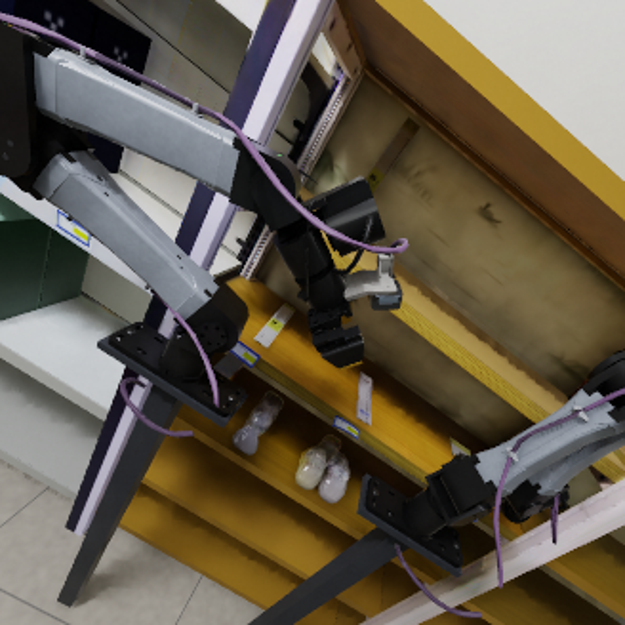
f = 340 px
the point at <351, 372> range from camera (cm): 85
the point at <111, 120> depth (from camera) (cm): 38
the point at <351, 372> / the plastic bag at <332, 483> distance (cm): 30
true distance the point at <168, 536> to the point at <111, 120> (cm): 118
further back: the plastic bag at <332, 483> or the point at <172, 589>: point at <172, 589>
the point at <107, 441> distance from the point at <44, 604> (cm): 54
